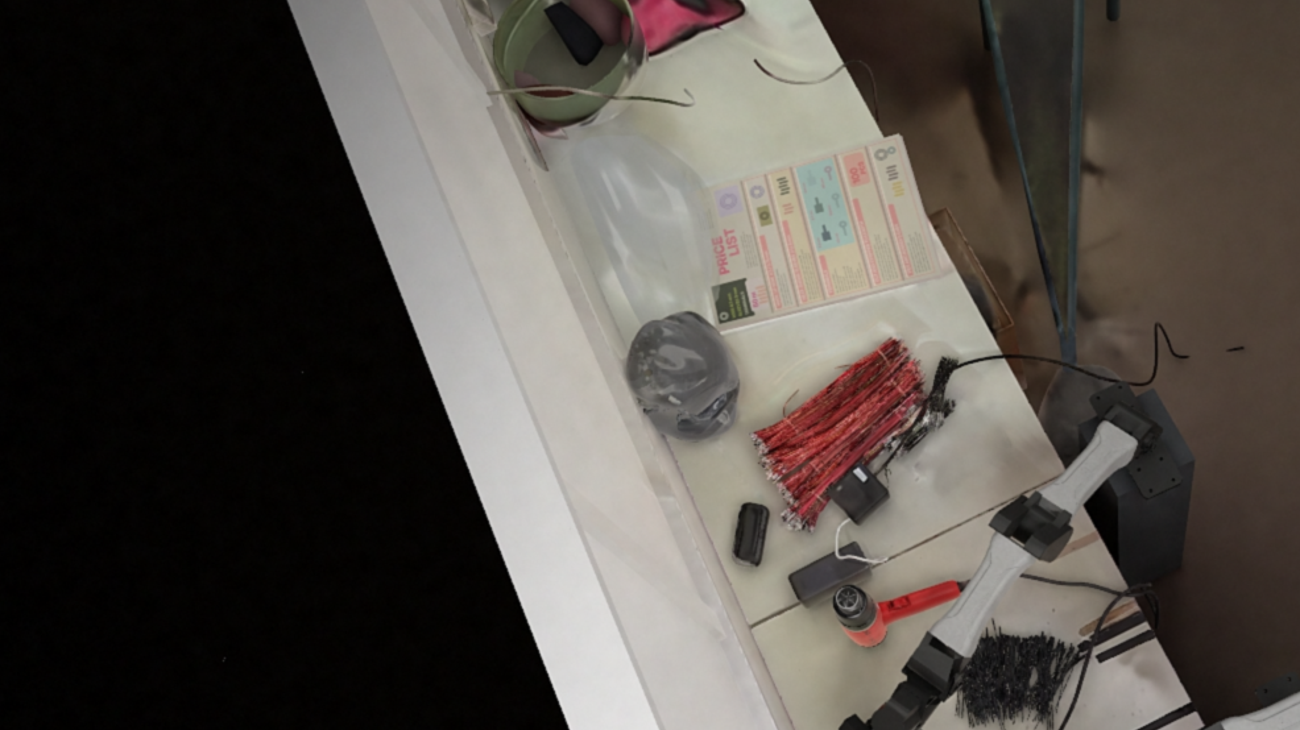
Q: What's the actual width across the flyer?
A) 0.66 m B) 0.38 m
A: B
